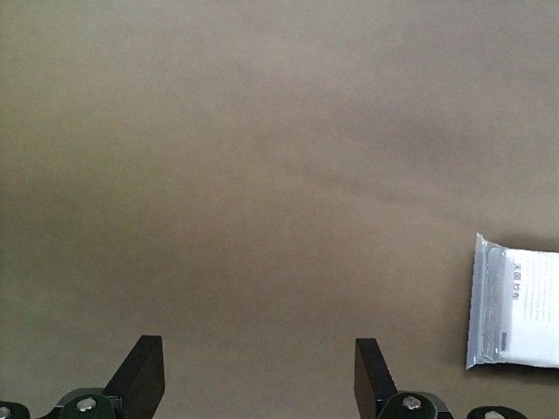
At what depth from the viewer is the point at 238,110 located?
13.41 inches

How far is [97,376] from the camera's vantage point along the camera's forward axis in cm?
32.3

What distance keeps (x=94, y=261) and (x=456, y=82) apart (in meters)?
0.306

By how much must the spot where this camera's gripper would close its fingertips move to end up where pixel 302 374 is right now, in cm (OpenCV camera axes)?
(2.4, 6.6, 16.0)

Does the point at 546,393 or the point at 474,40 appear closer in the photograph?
the point at 546,393

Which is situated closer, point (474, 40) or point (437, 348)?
point (437, 348)

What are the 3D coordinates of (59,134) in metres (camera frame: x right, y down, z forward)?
(-0.168, -0.057, 0.340)

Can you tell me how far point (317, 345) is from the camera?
0.324 metres

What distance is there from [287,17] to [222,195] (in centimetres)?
15.0

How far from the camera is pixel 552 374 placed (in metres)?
0.321

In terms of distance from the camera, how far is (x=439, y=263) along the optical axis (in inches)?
12.96

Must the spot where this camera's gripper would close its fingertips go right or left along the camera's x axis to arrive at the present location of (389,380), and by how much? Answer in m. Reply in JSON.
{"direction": "right", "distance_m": 0.038}

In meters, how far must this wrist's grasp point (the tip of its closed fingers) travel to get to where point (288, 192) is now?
0.185

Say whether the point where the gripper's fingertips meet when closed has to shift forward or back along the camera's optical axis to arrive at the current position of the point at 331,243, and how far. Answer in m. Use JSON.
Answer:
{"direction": "forward", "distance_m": 0.169}

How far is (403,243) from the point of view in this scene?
33.1 centimetres

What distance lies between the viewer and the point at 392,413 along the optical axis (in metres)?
0.106

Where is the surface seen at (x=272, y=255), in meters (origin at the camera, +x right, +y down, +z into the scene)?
(-0.005, 0.034, 0.331)

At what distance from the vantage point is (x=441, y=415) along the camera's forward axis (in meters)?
0.115

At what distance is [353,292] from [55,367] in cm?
22.5

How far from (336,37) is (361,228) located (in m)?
0.150

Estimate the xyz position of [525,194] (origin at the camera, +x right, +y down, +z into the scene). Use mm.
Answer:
(185, -11, 333)

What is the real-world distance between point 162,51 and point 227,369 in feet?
0.808

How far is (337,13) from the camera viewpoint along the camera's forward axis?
1.139ft

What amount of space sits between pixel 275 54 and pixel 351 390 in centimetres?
25.9
